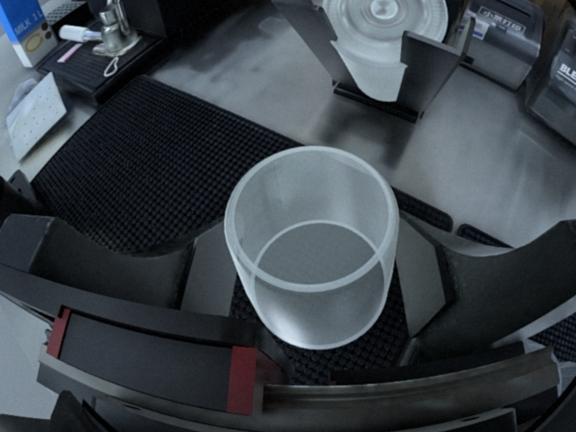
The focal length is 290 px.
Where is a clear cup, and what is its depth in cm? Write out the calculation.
Location: (316, 208)
Opposite edges: (239, 277), (398, 213)
Span in the image = √((398 − 239)² + (277 − 213)²) = 171 px
True span ≈ 6.2 cm
Depth = focal length × true span / span in the image = 290 × 6.2 / 171 = 10.5 cm
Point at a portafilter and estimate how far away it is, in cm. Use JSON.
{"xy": [107, 36], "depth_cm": 33.4}
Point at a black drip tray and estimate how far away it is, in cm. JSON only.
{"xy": [89, 74], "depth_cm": 34.2}
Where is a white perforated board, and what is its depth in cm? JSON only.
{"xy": [27, 134], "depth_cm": 28.8}
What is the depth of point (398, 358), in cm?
18.4
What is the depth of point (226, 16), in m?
0.47
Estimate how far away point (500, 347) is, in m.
0.06
